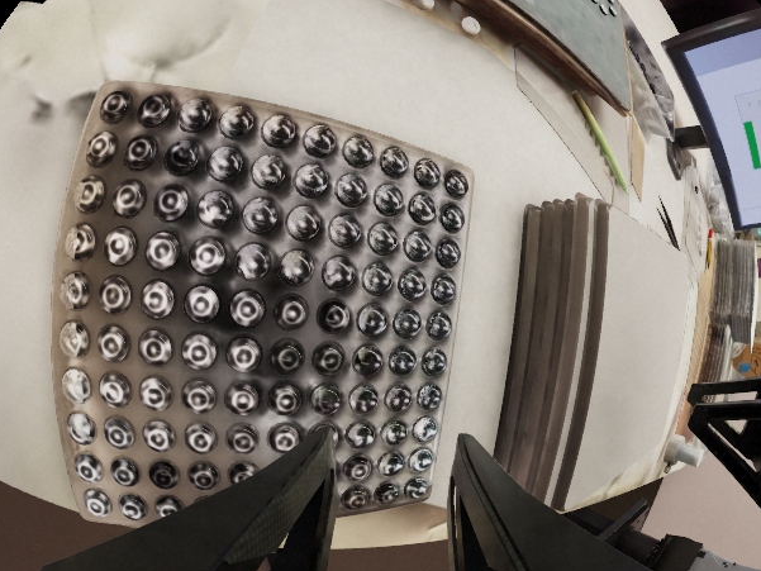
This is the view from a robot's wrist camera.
[request] Tell me the sideways distance I'd have to cover to line up with point x=252, y=403. I need it in inches. Leave out the unit. Use signs: + is left.
[reply] +2.6
[request] How far is point x=248, y=305 displaced sideways from the gripper fingers (inches)? Leave out the unit. Positive means left.
[reply] +2.5
[request] How far is the fingertip position from point x=622, y=291 (inches)? Leave out the unit.
[reply] 7.5
[request] How far is point x=252, y=403 in front of your fingers, counting only the gripper's forward direction (inches)? Leave out the unit.
[reply] 1.8
[request] Suppose you drive the end effector forward by 3 in. Would you still come up short of point x=248, y=305? Return a boolean.
[reply] False
